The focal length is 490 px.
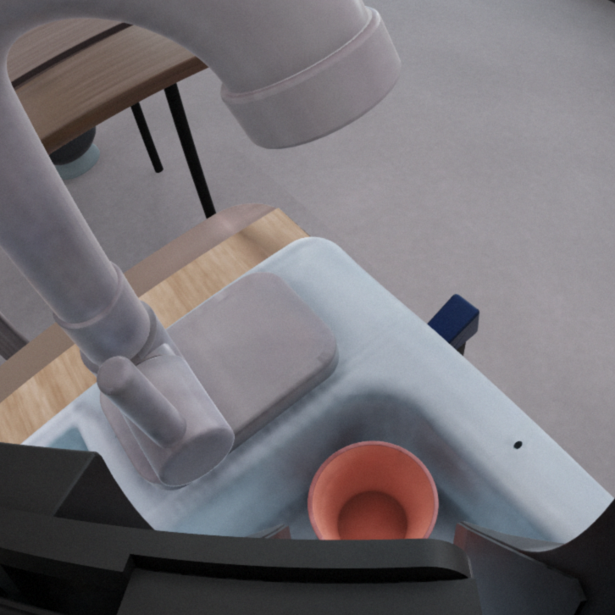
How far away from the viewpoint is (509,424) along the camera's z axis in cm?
16.1

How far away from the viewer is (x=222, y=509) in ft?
0.560

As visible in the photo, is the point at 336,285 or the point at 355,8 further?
the point at 336,285

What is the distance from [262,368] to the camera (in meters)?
0.173

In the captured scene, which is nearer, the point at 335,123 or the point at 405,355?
the point at 335,123

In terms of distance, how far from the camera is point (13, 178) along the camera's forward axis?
0.082 m

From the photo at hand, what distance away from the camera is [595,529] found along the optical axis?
5.5 cm

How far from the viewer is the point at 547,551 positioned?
7.1 cm

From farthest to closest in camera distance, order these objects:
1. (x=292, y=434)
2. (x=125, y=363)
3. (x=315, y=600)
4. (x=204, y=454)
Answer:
(x=292, y=434)
(x=204, y=454)
(x=125, y=363)
(x=315, y=600)

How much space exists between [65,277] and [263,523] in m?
0.139

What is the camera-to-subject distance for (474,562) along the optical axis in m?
0.115

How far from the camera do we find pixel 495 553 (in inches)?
3.82

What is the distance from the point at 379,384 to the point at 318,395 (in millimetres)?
23

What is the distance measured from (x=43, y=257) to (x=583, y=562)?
116mm

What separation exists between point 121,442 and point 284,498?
72 millimetres

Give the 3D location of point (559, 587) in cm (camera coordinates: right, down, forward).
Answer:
(3.9, 4.5, 6.2)

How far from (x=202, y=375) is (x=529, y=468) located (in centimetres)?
12.0

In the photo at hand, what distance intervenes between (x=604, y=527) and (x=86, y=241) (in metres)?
0.115

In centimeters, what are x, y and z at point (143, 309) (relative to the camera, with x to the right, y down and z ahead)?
(-4.8, 0.0, 13.8)

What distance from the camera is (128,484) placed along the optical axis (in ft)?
0.539

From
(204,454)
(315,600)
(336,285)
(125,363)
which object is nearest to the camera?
(315,600)

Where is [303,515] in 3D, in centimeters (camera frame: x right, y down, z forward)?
(-0.3, 9.0, 20.3)

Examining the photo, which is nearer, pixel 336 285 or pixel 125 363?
pixel 125 363
